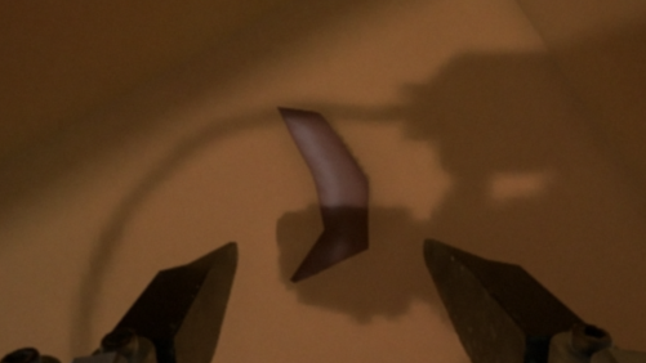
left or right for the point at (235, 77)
Left
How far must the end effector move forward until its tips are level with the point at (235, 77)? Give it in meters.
0.046 m
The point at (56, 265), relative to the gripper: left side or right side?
Left
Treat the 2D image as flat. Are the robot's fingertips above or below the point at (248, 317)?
Above
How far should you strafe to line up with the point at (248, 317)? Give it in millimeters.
Left: 30 mm
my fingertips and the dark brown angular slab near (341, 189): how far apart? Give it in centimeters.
2.8 cm
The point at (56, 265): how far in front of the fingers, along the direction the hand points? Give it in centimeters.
2.5 cm
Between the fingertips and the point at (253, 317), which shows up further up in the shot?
The fingertips
